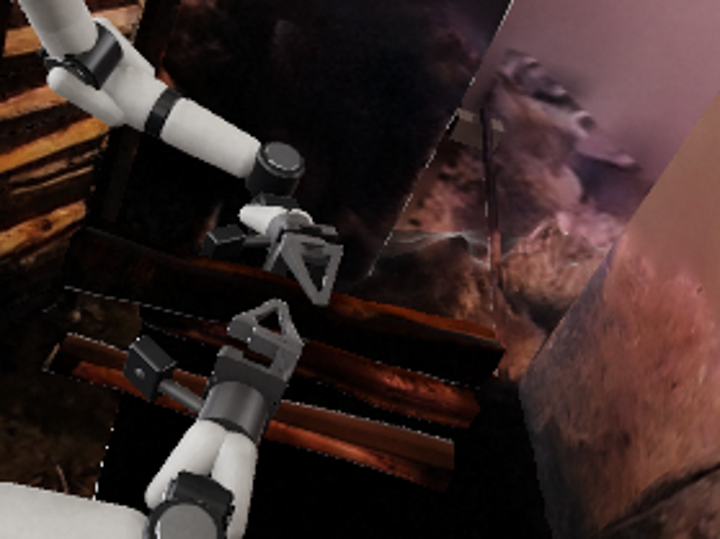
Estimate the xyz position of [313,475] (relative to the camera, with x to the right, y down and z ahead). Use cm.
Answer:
(-5.6, 23.0, 110.1)

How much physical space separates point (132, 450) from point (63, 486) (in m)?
1.004

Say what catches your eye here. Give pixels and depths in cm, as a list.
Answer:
- long plank (316, 429): 113.3 cm

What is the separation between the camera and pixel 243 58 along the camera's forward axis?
7.347 ft

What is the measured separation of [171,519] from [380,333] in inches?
13.56

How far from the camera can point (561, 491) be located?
1174 millimetres

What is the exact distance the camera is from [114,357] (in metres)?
1.095

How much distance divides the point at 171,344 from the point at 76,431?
0.997 m

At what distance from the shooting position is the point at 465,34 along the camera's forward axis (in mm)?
2178

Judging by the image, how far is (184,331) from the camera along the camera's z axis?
45.91 inches

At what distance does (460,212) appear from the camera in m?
2.944

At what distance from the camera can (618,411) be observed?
3.618 ft

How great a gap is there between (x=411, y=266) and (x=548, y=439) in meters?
1.472

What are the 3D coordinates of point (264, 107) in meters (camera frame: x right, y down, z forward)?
(-0.243, -0.413, 2.315)

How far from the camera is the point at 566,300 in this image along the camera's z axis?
2732 mm
